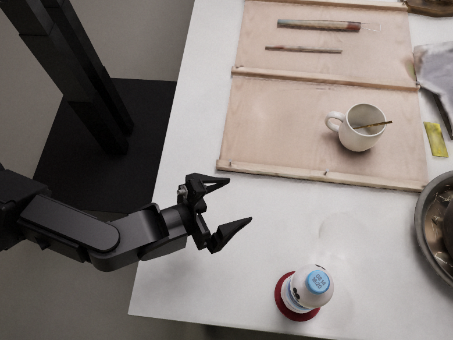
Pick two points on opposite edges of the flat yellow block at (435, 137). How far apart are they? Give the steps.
Actual size ≈ 8.8 cm
Endpoints: (431, 122), (440, 157)
Apparent size = √((440 − 431)² + (157 − 122)²) = 36 px
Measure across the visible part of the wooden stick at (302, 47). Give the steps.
Actual size ≈ 20.2 cm
Endpoints: (265, 46), (342, 50)
Apparent size = √((342 − 265)² + (50 − 46)²) = 77 px
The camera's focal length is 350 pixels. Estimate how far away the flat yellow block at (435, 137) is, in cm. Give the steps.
Distance = focal length × actual size ÷ apparent size = 350 × 8.8 ÷ 36 = 85.6 cm
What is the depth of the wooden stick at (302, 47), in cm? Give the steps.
Distance = focal length × actual size ÷ apparent size = 350 × 20.2 ÷ 77 = 91.8 cm
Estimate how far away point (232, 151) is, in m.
0.806
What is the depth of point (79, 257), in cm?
53.2
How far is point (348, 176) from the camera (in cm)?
75.0
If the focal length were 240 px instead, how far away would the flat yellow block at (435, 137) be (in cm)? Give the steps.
Distance = focal length × actual size ÷ apparent size = 240 × 8.8 ÷ 36 = 58.7 cm
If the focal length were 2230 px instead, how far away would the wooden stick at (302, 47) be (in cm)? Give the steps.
Distance = focal length × actual size ÷ apparent size = 2230 × 20.2 ÷ 77 = 585.0 cm
